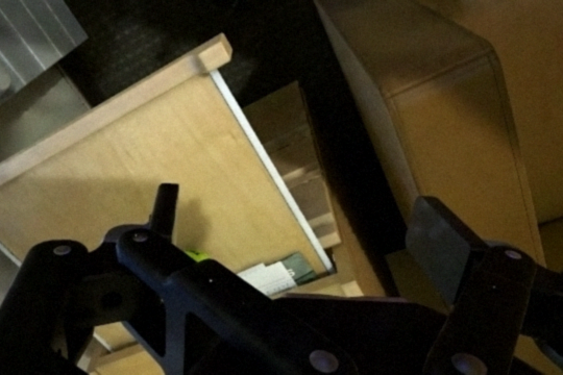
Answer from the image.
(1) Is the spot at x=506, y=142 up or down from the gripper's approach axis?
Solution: Move the gripper down.
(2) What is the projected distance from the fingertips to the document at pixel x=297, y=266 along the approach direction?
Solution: Estimated 27.9cm.
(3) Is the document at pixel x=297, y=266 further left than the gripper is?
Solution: No
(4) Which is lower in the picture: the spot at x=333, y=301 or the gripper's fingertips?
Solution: In the picture, the spot at x=333, y=301 appears lower than the gripper's fingertips.
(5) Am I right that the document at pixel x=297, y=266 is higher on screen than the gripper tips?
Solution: No.
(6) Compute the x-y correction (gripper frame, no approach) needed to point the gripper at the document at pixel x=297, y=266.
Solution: Move 6.5cm to the right and 22.6cm down.
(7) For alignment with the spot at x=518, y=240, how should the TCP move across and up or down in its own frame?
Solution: It needs 30.6cm to the right and 17.9cm down.
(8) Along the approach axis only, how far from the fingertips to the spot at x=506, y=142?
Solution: About 24.1cm along the axis.
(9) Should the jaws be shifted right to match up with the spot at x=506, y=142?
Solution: Yes
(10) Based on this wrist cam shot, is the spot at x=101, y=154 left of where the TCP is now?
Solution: Yes
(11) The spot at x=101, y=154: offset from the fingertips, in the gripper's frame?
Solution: Move 15.2cm to the left, 8.1cm down and 27.7cm forward.
